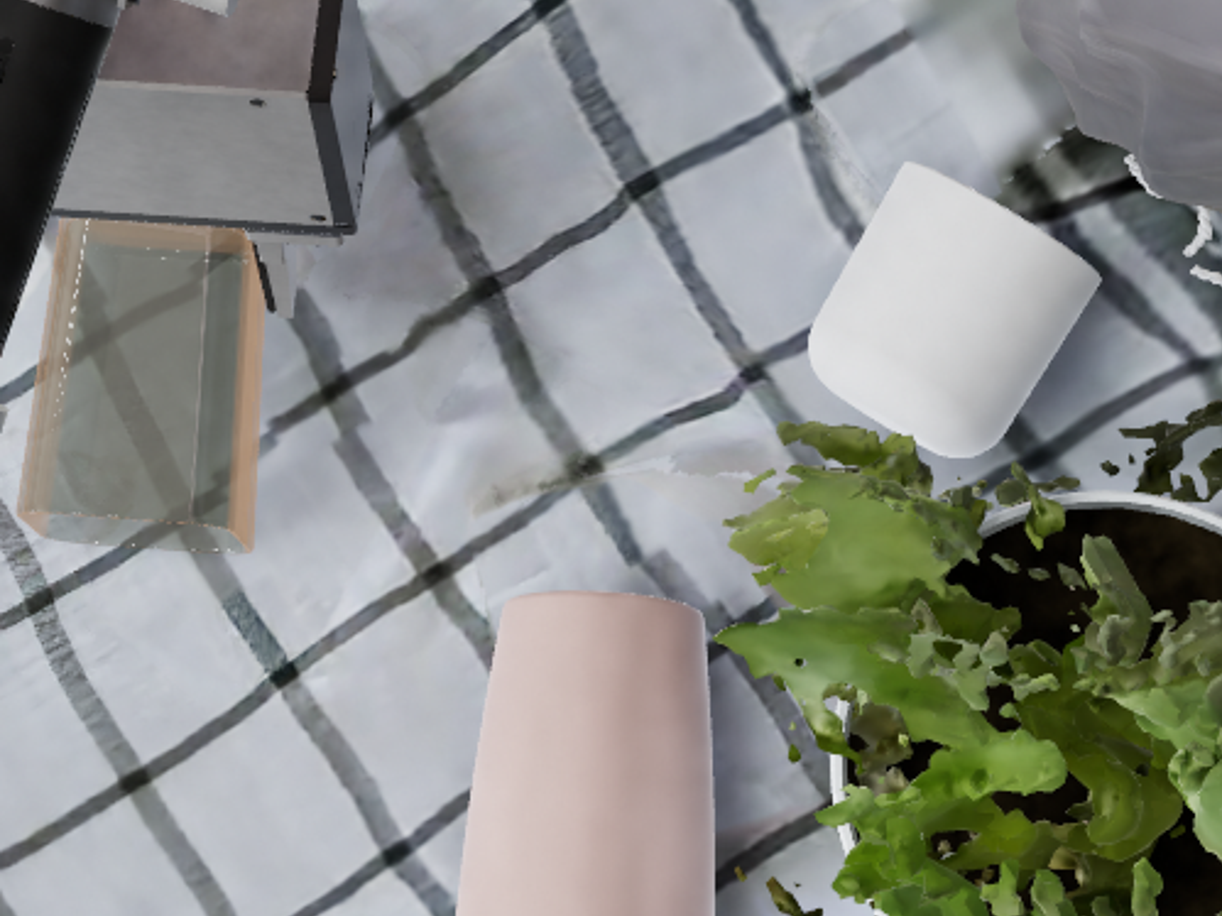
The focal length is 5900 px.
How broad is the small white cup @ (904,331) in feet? 0.2
